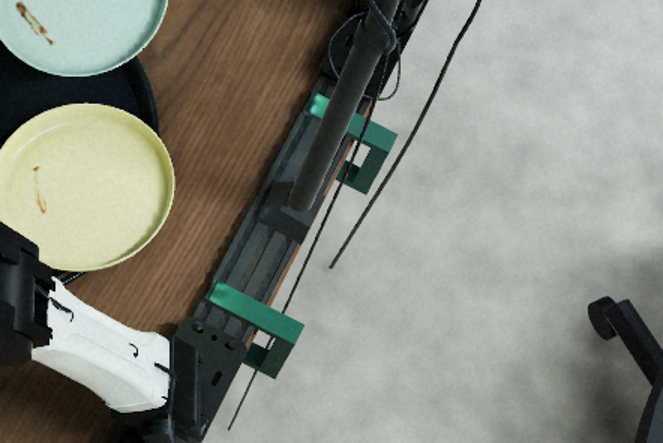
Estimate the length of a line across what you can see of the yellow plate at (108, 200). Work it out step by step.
Actual size ≈ 17.9 cm
Edges: (22, 124), (146, 244)
Size in pixels = √((146 - 22)² + (244 - 124)²) = 173 px
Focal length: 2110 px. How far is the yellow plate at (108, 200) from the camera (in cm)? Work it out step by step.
Depth = focal length · actual size / size in pixels = 2110 · 17.9 / 173 = 218.3 cm
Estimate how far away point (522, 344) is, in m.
2.90
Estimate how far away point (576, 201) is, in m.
3.02
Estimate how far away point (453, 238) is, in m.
2.96
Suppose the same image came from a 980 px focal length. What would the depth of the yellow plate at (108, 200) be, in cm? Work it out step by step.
Depth = focal length · actual size / size in pixels = 980 · 17.9 / 173 = 101.4 cm
